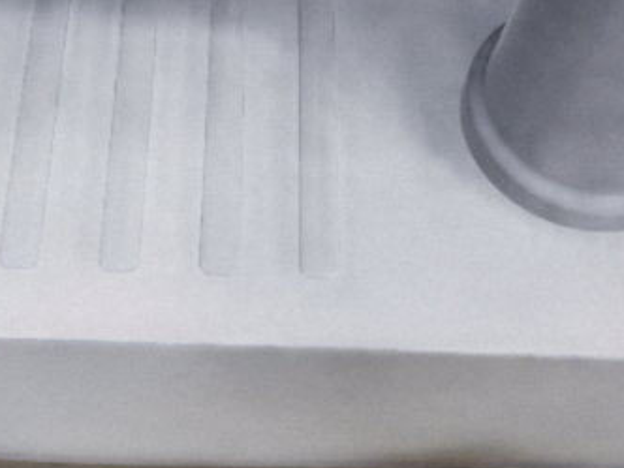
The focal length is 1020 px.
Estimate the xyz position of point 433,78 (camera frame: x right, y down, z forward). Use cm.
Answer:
(2.5, -3.2, 21.1)

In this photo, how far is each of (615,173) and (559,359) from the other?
1.41 inches

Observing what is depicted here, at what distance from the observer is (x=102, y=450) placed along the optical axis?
261 millimetres

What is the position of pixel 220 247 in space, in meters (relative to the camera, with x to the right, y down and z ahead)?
(-0.017, 0.002, 0.190)

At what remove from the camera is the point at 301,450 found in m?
0.260

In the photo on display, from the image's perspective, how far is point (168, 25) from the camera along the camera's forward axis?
0.691ft

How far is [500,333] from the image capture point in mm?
188

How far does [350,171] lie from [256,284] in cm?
3.0

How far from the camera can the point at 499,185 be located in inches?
7.86

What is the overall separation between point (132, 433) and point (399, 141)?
99 mm

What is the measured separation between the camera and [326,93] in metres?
0.206

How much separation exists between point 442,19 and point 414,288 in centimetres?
6.2

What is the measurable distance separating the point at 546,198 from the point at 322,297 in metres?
0.046

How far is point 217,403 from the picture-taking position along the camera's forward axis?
22.1cm

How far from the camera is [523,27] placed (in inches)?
6.95

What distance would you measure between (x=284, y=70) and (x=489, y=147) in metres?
0.044

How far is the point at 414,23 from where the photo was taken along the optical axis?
21.6 centimetres

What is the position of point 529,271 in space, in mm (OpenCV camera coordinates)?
(40, 7, 194)
